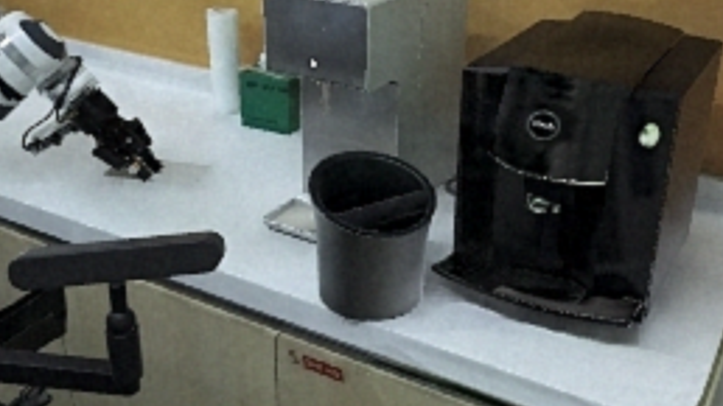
The white paper towel roll @ x=222, y=57 and the spot at x=455, y=326: which one is nearer to the camera?
The spot at x=455, y=326.
Guess how far the black coffee machine @ x=545, y=222 is from the lens. Use millimeters.
1157 mm.
Judging from the image, how far is the spot at x=609, y=239 from the black coffee machine @ x=545, y=222 (millimeters)?
103 mm.
depth check: the spot at x=295, y=147 vs the black bin @ x=379, y=197, which is farther
The spot at x=295, y=147.
How much distance separates the camera from the spot at x=466, y=393 (millimeters)?
1142 mm.
Would the spot at x=536, y=337 be farther from the viewpoint than the spot at x=424, y=163?
No.
Can you tell if the spot at x=18, y=96 is more than 600 mm away from the camera?
Yes.
Looking at this photo, what's the depth of the spot at x=609, y=239 (millimeters)?
1081 mm.
